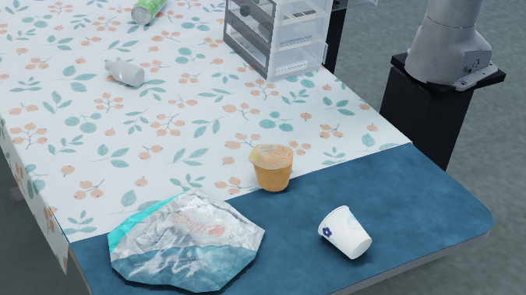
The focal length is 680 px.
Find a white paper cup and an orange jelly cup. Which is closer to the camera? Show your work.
White paper cup: pixel (340, 232), depth ~ 110.2 cm
Orange jelly cup: pixel (276, 157), depth ~ 123.2 cm
Depths: 110.2 < 123.2
Closer: white paper cup
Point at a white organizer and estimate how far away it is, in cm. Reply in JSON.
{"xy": [277, 15], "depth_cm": 143.4}
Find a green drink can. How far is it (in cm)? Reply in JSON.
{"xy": [147, 3], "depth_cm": 169.2}
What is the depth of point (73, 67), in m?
1.536
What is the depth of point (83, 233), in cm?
112.8
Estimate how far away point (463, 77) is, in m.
1.554
